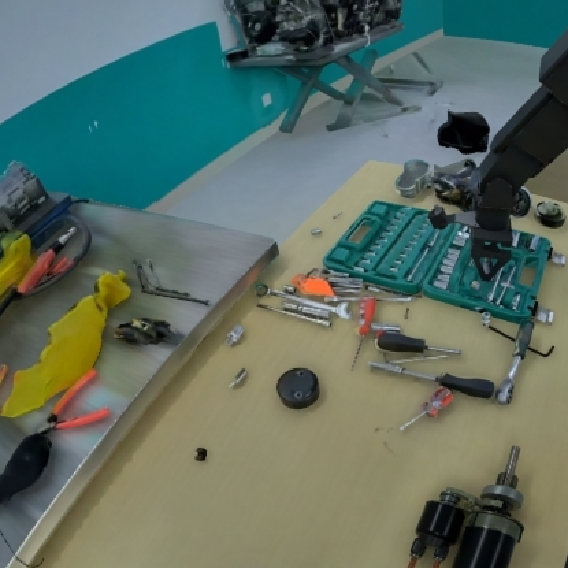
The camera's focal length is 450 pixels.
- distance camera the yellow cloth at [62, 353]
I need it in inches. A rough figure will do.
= 28
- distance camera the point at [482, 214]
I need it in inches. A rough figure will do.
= 26
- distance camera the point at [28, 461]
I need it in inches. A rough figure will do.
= 22
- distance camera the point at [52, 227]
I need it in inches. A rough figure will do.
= 43
